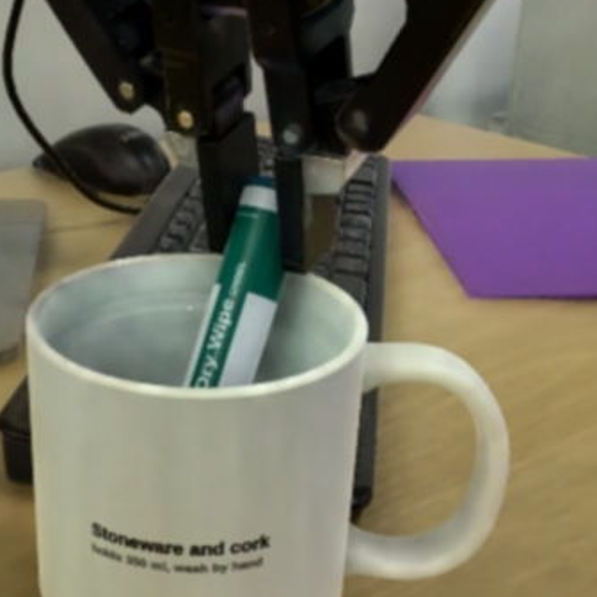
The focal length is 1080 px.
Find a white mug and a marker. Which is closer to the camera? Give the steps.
White mug: at (144, 485), depth ≈ 25.1 cm
Marker: at (254, 292), depth ≈ 29.4 cm
Comparison: 25.1 < 29.4
Closer to the camera: white mug
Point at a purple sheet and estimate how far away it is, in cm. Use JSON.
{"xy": [500, 208], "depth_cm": 69.3}
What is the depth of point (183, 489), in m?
0.249
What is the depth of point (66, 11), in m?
0.288
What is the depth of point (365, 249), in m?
0.586
